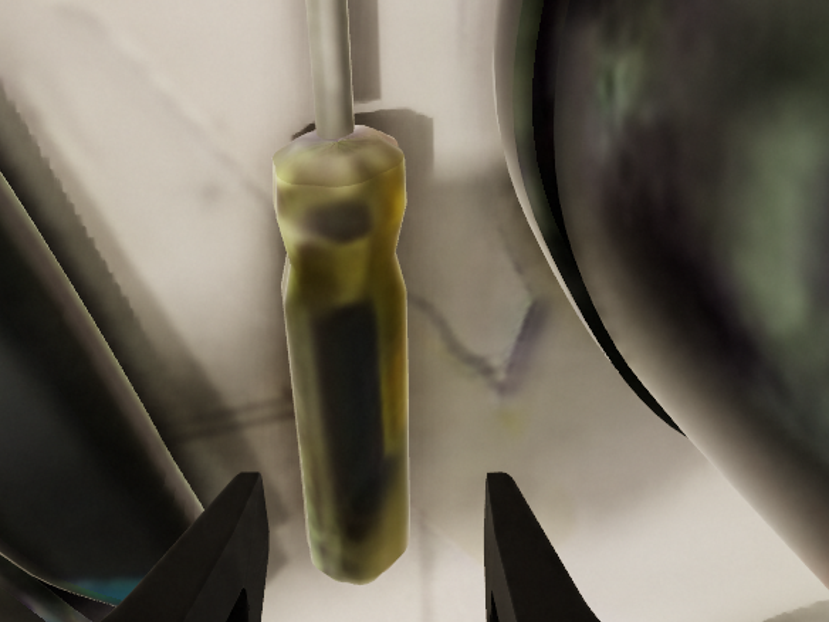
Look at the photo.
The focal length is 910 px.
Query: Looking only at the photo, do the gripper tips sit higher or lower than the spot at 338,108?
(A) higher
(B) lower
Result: B
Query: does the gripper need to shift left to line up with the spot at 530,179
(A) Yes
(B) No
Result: B
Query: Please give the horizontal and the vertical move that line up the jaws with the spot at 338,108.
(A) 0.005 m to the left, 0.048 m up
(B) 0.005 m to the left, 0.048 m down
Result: A
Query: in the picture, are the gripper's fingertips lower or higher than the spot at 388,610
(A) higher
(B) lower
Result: A
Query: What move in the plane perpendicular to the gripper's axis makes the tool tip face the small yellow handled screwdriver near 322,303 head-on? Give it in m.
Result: 0.008 m to the left, 0.019 m up
